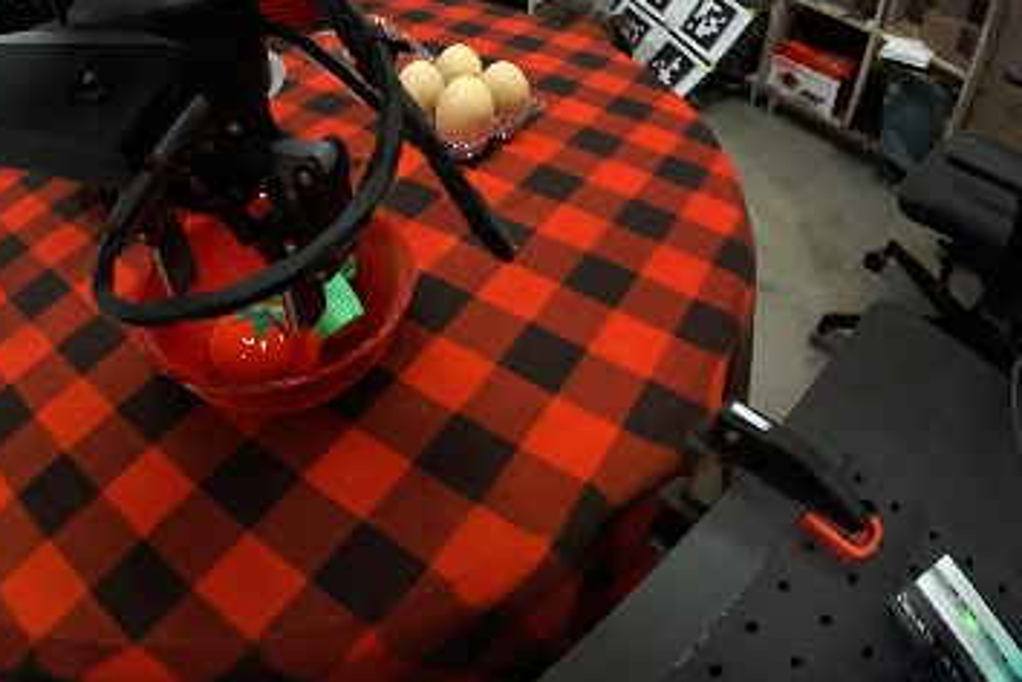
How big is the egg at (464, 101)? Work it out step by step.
Actual span ≈ 4.4 cm
Opposite edges: (464, 78), (464, 135)
Span in the image = 135 - 78 = 57 px
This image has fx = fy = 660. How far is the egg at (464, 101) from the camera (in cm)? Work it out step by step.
Distance from the camera = focal length × actual span / span in the image = 660 × 4.4 / 57 = 50.9 cm
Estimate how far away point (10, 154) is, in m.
0.161
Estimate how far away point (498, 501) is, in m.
0.311
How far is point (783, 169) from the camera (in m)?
1.938
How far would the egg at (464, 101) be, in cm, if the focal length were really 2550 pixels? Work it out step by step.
Distance from the camera = focal length × actual span / span in the image = 2550 × 4.4 / 57 = 196.8 cm
